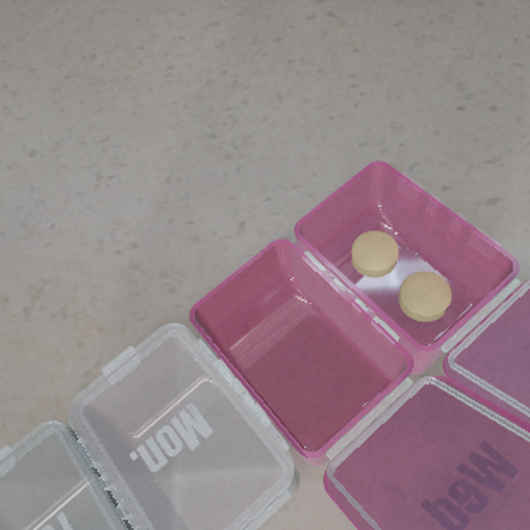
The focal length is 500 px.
The estimated width of the cream pill at <426, 289> is 0.4 inches.
